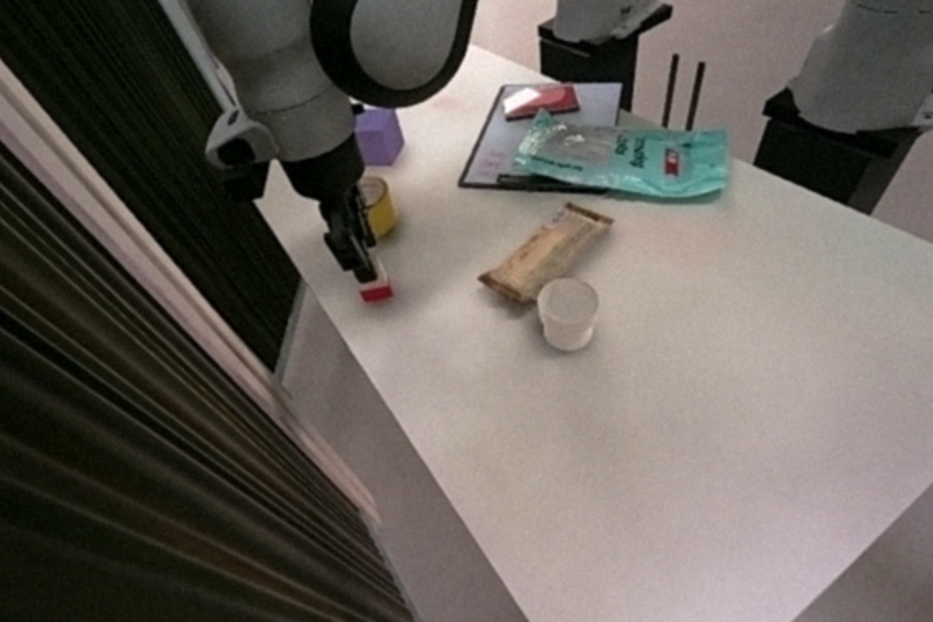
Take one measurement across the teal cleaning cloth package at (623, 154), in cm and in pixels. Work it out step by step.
Physical size ≈ 28.0 cm
Edge pixels: (521, 143), (727, 166)
Size in the image = sqrt((727 - 521)^2 + (166 - 143)^2) = 207 px
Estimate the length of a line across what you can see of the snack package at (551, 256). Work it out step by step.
Physical size ≈ 6.2 cm
Edge pixels: (532, 233), (564, 271)
Size in the image = sqrt((564 - 532)^2 + (271 - 233)^2) = 50 px
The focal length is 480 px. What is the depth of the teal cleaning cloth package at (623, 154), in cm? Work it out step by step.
Distance = focal length * physical size / size in the image = 480 * 28.0 / 207 = 64.9 cm
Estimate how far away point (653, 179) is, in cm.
64.1
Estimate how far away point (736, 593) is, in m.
0.350
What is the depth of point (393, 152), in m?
0.792
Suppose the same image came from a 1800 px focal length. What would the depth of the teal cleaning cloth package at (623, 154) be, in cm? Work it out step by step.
Distance = focal length * physical size / size in the image = 1800 * 28.0 / 207 = 243.5 cm
